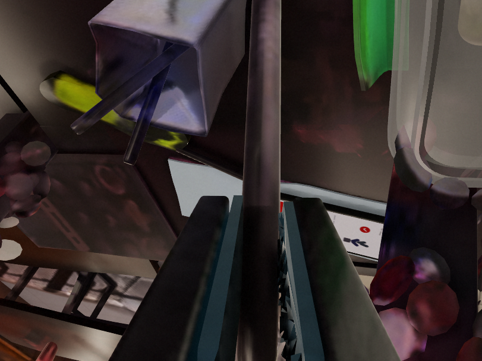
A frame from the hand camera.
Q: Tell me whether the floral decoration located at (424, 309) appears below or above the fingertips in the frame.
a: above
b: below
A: b
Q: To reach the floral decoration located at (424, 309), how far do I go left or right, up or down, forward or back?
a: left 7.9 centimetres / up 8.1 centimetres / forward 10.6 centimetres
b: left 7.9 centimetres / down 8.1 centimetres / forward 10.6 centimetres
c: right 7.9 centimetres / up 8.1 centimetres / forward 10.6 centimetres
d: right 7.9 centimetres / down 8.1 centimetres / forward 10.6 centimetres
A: d
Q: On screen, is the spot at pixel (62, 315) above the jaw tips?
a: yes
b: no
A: b
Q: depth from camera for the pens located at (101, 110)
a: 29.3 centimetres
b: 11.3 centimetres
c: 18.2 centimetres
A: a
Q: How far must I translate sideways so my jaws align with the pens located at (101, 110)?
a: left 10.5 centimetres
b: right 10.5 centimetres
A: a
